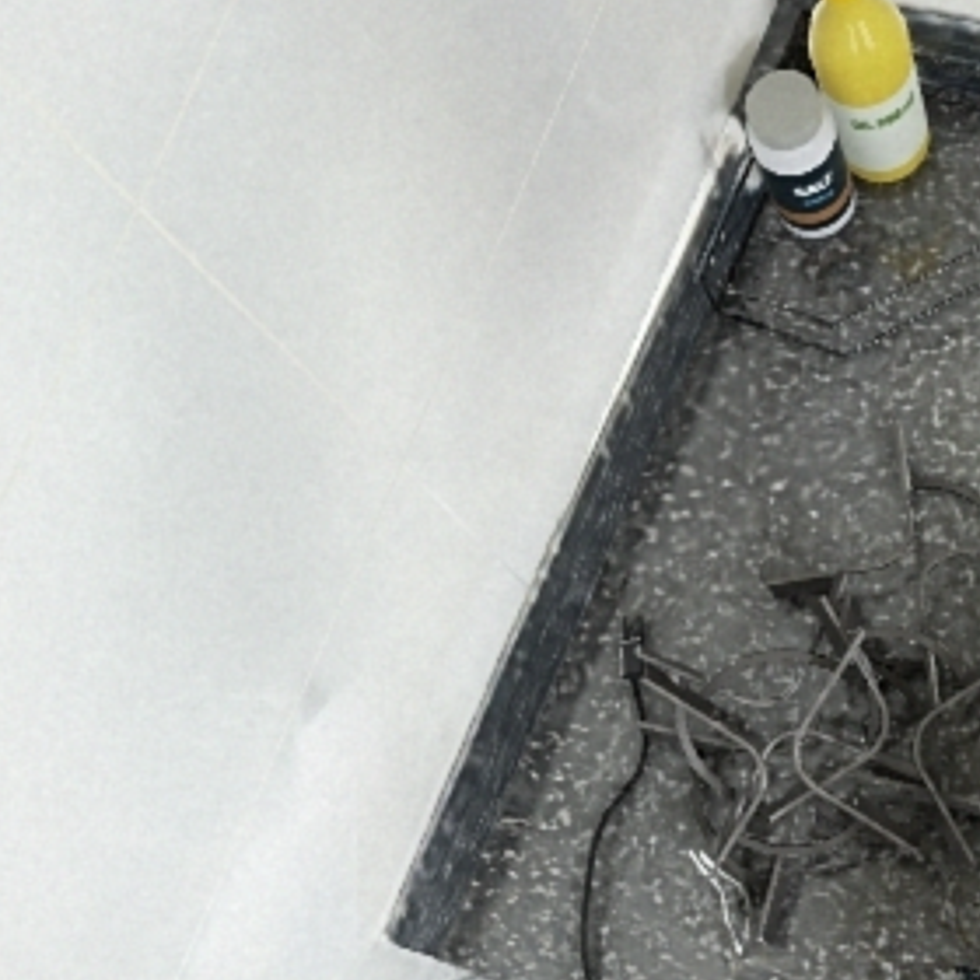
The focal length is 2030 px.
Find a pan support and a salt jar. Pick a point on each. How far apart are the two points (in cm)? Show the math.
Pan support: at (694, 708), depth: about 136.5 cm
Salt jar: at (813, 169), depth: about 146.1 cm
Offset across the image: about 39.6 cm
Depth offset = 146.1 - 136.5 = 9.6 cm
Total distance = sqrt(offset across the image^2 + depth offset^2) = sqrt(39.6^2 + 9.6^2) = 40.7 cm
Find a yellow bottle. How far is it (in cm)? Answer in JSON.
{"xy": [855, 26], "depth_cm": 137.6}
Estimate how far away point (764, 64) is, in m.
1.523
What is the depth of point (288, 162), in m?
0.999
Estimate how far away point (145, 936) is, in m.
1.126
